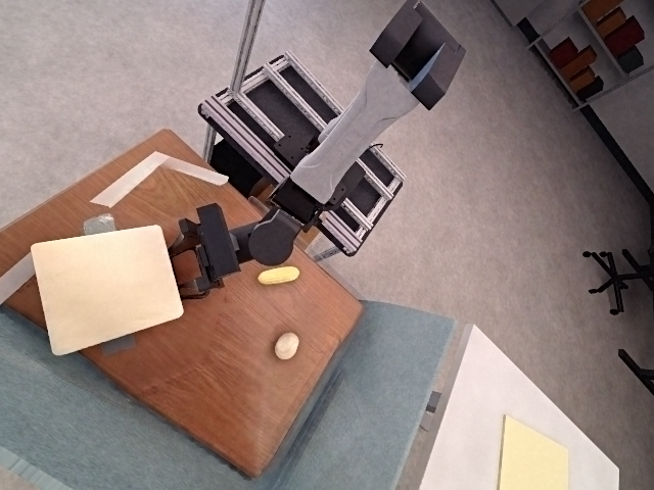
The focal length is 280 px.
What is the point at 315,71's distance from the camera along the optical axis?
174.4 centimetres

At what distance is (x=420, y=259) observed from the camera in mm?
1757

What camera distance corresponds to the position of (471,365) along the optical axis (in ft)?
2.420

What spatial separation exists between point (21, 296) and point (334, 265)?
115.8 centimetres

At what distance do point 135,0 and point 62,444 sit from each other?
1848 millimetres

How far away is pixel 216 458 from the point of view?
0.488 m

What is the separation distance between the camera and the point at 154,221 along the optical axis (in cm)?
52.7

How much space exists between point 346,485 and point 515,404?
1.821ft

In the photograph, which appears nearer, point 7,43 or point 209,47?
point 7,43

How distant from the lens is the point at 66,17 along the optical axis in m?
1.160

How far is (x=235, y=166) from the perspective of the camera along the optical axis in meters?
0.838

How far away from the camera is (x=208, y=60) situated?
142.0cm

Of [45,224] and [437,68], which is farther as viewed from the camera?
[45,224]

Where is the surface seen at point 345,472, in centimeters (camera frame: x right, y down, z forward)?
(3.4, 41.1, 51.2)

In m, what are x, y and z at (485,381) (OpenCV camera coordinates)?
(0.417, 0.357, 0.748)

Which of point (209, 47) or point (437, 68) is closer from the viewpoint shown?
point (437, 68)

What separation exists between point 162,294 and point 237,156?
55.2 centimetres

